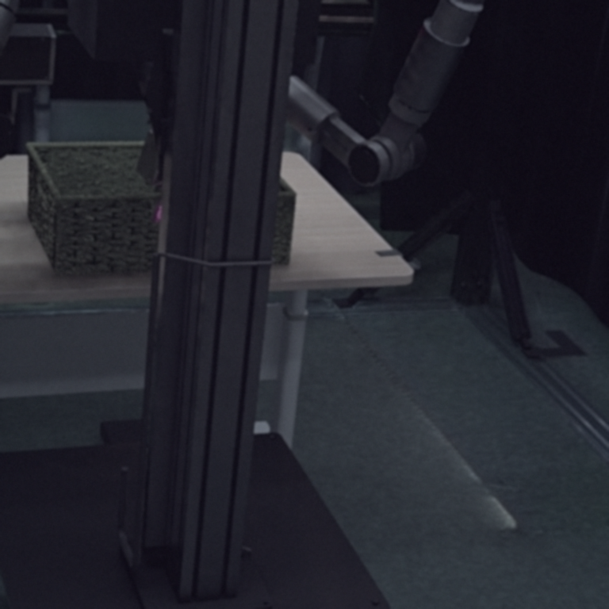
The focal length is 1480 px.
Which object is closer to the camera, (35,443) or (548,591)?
(548,591)

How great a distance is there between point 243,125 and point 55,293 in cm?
59.6

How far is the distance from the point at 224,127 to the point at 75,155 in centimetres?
79.1

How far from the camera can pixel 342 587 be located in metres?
2.048

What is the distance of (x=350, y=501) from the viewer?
2.910 meters

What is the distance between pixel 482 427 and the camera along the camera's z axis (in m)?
3.253

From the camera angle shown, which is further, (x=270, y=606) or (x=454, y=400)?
(x=454, y=400)

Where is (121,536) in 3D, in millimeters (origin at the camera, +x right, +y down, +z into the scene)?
(-248, 315, 2013)

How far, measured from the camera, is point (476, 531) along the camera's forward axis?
2857 millimetres

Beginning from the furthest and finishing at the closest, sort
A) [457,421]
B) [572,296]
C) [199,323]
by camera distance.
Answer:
[572,296] > [457,421] > [199,323]

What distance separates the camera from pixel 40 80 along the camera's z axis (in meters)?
2.184

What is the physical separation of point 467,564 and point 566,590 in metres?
0.186

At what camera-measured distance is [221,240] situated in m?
1.746

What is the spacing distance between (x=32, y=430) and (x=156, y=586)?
3.687 feet

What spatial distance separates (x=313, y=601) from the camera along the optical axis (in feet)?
6.595

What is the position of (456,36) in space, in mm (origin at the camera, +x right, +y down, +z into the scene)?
(205, -361, 1998)

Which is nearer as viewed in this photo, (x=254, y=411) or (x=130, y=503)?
(x=254, y=411)

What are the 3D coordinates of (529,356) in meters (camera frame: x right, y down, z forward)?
(0.539, 0.125, 3.556)

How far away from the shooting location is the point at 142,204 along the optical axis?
2.232m

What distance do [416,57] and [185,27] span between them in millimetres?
437

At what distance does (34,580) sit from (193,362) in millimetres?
406

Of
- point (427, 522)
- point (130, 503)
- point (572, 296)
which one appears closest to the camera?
point (130, 503)

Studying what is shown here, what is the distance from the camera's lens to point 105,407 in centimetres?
315.9
